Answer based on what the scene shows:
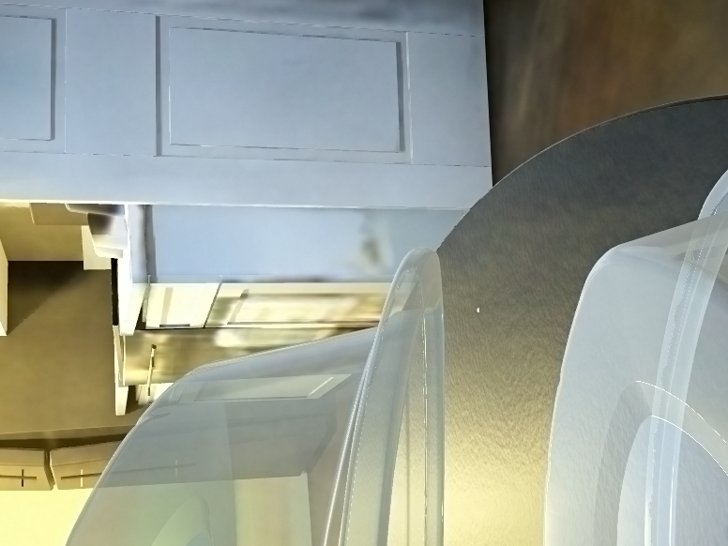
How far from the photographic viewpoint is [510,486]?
0.454 m

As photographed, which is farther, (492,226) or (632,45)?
(632,45)

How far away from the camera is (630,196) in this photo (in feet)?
1.132

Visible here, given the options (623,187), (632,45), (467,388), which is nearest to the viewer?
(623,187)

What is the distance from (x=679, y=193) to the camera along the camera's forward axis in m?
0.315

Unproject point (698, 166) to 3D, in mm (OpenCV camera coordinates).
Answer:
(102, -32, 304)

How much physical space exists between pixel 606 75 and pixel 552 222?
164.1 centimetres

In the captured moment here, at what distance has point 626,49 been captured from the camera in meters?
1.880

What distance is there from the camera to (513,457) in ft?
1.478

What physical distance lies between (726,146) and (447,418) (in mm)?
282

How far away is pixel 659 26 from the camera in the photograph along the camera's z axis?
5.779 ft

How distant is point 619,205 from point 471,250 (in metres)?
0.153

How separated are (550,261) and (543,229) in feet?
0.048

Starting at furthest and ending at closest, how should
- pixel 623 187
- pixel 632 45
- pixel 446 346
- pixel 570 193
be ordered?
pixel 632 45, pixel 446 346, pixel 570 193, pixel 623 187

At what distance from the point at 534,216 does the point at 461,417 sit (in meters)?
0.137

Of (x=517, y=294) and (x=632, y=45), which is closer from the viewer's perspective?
(x=517, y=294)

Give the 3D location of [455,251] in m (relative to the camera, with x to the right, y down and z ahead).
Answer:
(0.048, -0.011, 0.525)

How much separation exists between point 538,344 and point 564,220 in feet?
0.186

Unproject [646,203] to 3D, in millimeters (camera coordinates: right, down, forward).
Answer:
(95, -23, 335)

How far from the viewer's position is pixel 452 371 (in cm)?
53.1

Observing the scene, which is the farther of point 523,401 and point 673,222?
point 523,401

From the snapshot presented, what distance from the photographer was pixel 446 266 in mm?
540

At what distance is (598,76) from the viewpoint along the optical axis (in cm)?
199.2
